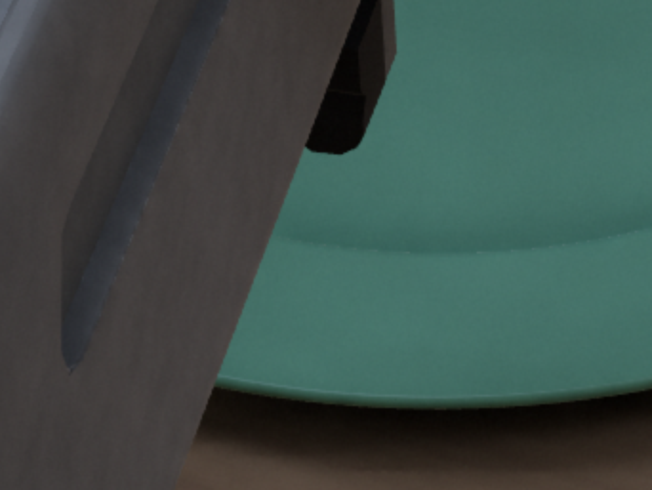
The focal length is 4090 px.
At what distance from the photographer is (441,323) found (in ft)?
1.93

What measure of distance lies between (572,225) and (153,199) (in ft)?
0.88

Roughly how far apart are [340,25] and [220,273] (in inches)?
1.58

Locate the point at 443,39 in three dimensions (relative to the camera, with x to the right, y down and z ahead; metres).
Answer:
(0.018, -0.032, 0.644)

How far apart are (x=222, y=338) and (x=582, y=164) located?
25.0cm

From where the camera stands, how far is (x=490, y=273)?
59.7 cm

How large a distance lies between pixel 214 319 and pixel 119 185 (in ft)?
0.10

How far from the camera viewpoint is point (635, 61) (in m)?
0.64

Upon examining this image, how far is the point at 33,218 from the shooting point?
31.6cm

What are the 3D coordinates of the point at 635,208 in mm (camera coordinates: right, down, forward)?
(47, -5, 615)

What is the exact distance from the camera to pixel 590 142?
62.6cm

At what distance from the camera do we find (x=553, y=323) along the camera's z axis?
588 mm

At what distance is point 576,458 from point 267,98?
215 millimetres

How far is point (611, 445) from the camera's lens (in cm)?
59.0

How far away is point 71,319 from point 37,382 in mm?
15

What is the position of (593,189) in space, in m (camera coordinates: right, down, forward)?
(0.041, -0.008, 0.619)

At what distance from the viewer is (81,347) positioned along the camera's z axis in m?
0.34

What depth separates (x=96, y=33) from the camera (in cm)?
32.5
